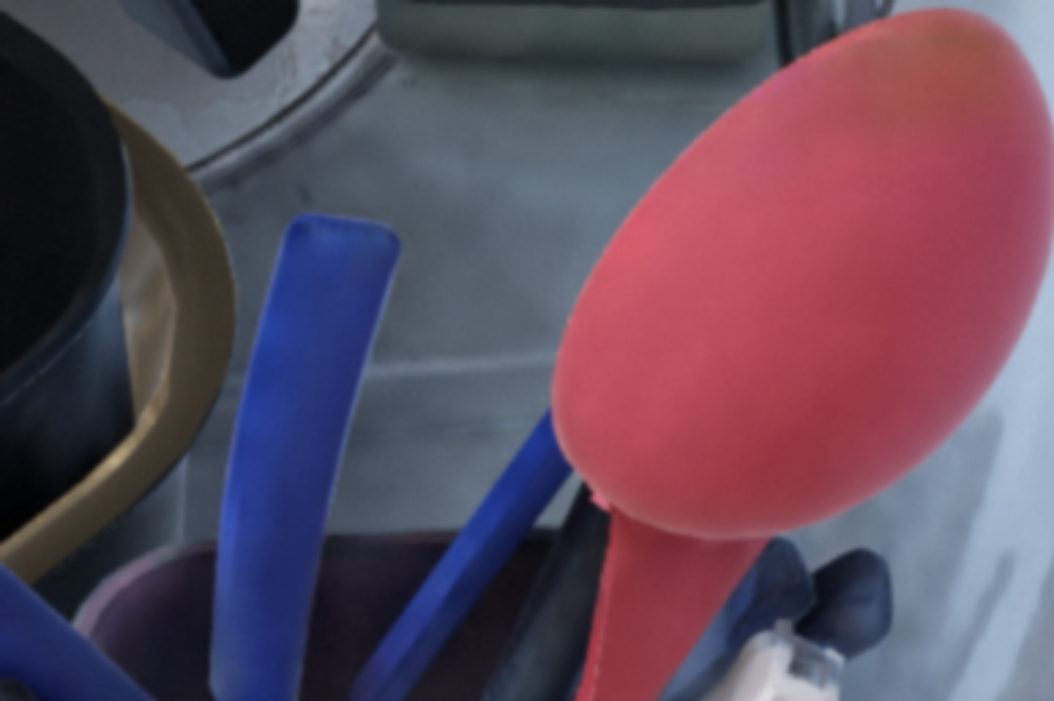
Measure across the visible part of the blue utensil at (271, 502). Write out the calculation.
Real size ≈ 1.4 cm
Edges: (224, 492), (327, 516)
Size in the image = √((327 − 224)² + (516 − 492)²) = 106 px
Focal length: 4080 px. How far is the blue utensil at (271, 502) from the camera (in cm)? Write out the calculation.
Distance from the camera = focal length × real size ÷ size in the image = 4080 × 1.4 ÷ 106 = 53.9 cm
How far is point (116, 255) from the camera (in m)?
0.580
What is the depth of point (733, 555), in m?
0.491
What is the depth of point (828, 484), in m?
0.460
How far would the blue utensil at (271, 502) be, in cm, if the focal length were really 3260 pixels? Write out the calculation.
Distance from the camera = focal length × real size ÷ size in the image = 3260 × 1.4 ÷ 106 = 43.1 cm
